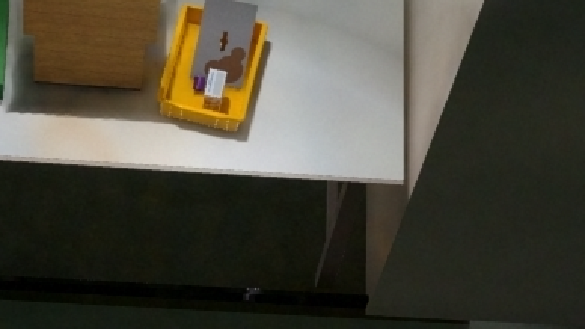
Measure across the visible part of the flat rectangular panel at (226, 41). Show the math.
Physical size ≈ 11.0 cm
Edge pixels: (197, 36), (250, 46)
Size in pixels = √((250 − 197)² + (46 − 36)²) = 54 px
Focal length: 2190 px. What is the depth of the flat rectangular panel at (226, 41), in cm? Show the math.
Distance from the camera = focal length × physical size / size in pixels = 2190 × 11.0 / 54 = 446.1 cm
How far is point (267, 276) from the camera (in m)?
5.153
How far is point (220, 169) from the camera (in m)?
4.460
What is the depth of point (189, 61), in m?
4.560
